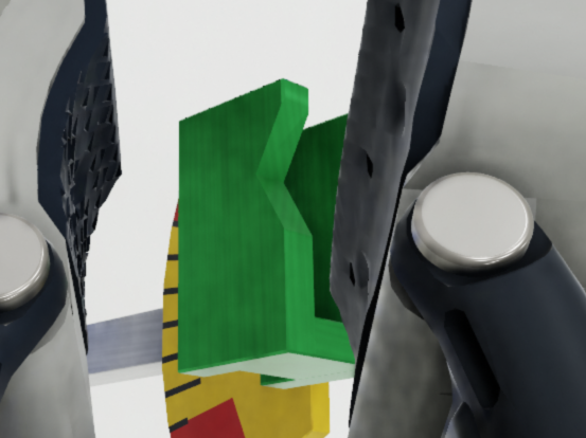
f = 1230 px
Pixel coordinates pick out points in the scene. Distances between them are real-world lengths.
Between pixel 410,317 and pixel 278,408, the distance is 18.2 centimetres.
Between pixel 148,418 and pixel 550,81, the object deeper in the scene is pixel 148,418.
The distance from pixel 415,131 to pixel 159,314 is 22.3 centimetres.
Between pixel 278,408 and pixel 78,417, the one closer to the camera is pixel 78,417.
Between pixel 415,131 and pixel 159,314, the one closer to the camera is pixel 415,131.
Pixel 410,317 lies at roughly 8.6 centimetres from the camera.
Measured in 3D, the distance from pixel 148,418 to pixel 78,417 is 40.9 centimetres.
